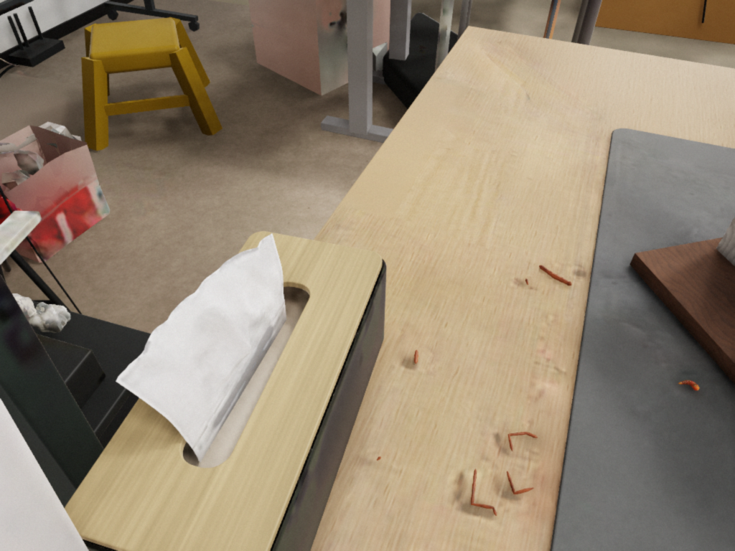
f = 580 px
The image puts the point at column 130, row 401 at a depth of 1175 mm.
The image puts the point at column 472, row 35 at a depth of 913 mm.
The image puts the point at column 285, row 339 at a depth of 382 mm.
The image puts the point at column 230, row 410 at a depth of 334 mm.
